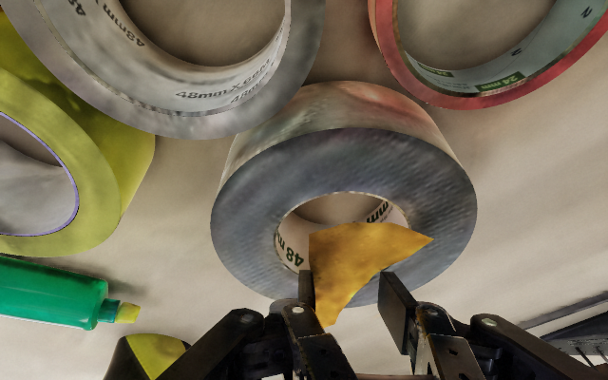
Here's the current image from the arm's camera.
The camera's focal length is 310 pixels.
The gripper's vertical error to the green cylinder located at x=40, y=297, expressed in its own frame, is 0.044m down.
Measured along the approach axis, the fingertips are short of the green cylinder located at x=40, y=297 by 0.075m.
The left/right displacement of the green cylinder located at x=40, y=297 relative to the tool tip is 0.220m left.
